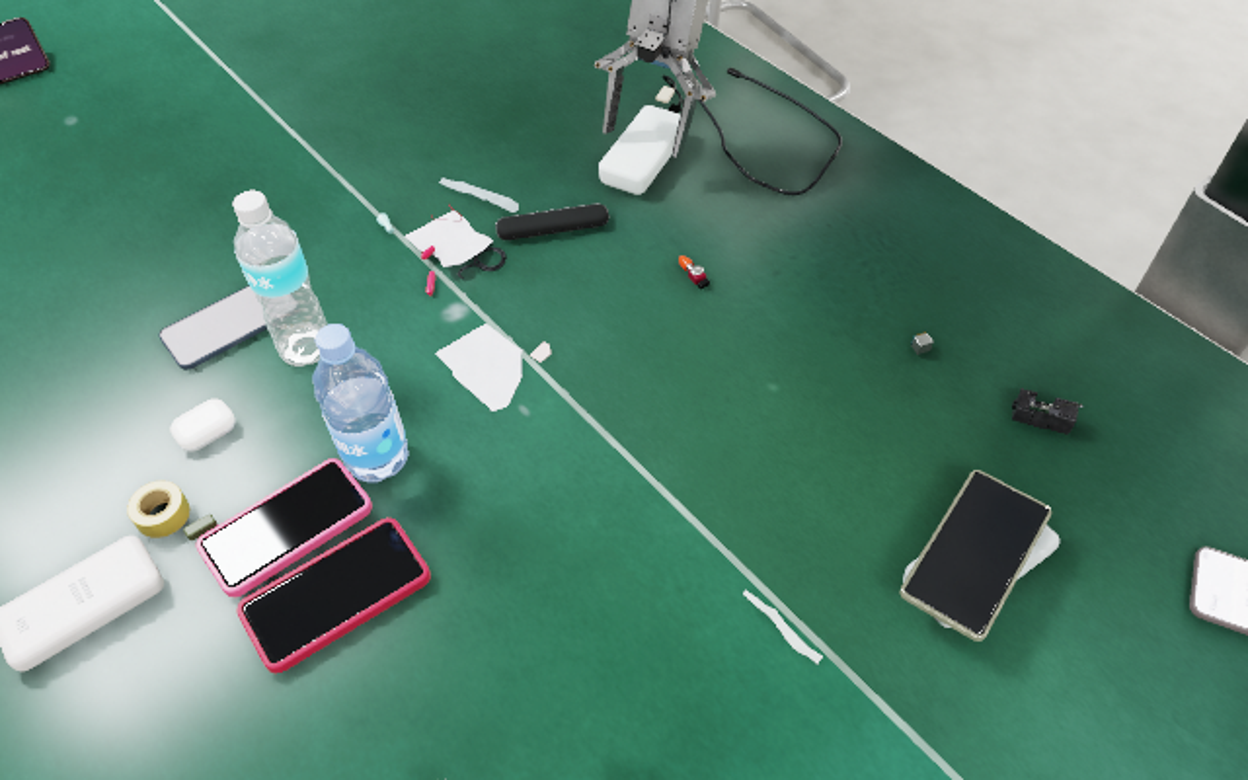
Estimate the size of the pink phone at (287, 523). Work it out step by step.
Real size ≈ 16.0 cm
Endpoints: (211, 572), (356, 481)
Size in pixels = √((356 - 211)² + (572 - 481)²) = 171 px
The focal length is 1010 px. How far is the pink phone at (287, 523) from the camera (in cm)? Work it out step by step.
Depth = focal length × real size / size in pixels = 1010 × 16.0 / 171 = 94.5 cm
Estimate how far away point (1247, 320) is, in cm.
113.3
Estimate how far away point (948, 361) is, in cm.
114.0
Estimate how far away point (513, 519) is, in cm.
101.6
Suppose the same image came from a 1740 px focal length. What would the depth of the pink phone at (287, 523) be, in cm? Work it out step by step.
Depth = focal length × real size / size in pixels = 1740 × 16.0 / 171 = 162.8 cm
